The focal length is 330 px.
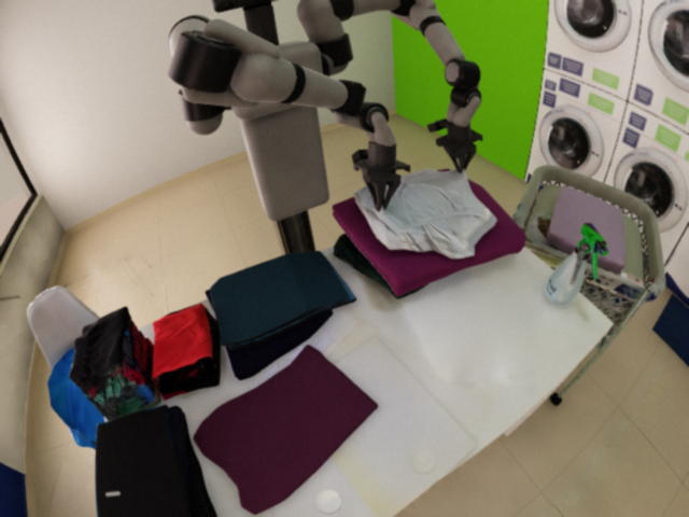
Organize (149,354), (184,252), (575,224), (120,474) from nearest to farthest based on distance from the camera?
(120,474) → (149,354) → (575,224) → (184,252)

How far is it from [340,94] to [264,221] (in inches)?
78.73

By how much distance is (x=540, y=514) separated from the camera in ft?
2.889

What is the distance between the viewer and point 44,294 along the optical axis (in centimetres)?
92.5

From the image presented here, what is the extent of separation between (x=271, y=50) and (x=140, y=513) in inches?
28.61

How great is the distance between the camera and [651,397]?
108.2cm

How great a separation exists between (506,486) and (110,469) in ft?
4.375

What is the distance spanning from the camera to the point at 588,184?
1.154 meters

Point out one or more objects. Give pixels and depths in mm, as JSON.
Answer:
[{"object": "light grey garment", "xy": [433, 226], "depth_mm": 701}, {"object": "folding board", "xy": [379, 448], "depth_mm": 501}]

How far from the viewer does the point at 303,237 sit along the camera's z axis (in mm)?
1046

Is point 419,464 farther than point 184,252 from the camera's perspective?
No

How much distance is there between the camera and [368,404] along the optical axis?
1.820 feet

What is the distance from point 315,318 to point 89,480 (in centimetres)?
161.0

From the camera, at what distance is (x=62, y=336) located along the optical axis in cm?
101.1

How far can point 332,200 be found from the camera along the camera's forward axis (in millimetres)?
2522

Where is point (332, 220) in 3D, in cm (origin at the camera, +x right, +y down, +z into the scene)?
(-8.7, -27.0, 234.2)

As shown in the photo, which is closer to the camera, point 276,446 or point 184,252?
point 276,446

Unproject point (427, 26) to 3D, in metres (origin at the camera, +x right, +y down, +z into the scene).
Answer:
(0.194, -0.540, 0.629)
